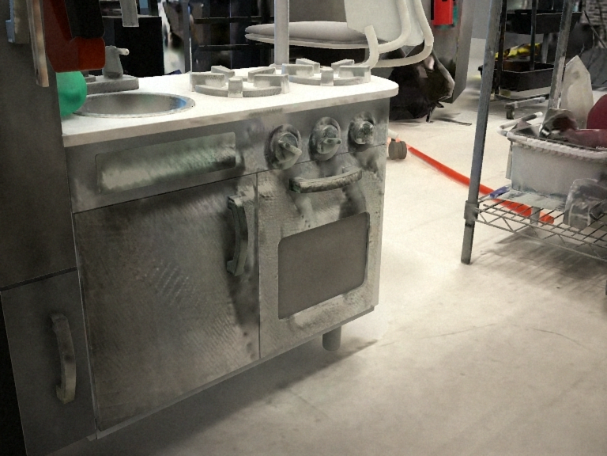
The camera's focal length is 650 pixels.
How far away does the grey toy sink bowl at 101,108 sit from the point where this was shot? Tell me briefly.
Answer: Looks like 84.3 cm.
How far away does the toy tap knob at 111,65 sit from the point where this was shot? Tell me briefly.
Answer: Looks like 88.2 cm.
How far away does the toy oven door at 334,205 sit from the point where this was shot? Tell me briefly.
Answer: Looks like 95.1 cm.
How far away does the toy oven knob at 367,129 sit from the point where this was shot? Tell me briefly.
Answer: Looks like 92.9 cm.
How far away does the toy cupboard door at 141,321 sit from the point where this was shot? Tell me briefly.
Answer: Looks like 77.1 cm.
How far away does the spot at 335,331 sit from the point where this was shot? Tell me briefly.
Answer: Looks like 109.3 cm.
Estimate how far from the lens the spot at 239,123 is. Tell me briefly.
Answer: 79.4 cm from the camera.
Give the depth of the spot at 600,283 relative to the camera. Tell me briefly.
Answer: That's 138.8 cm.
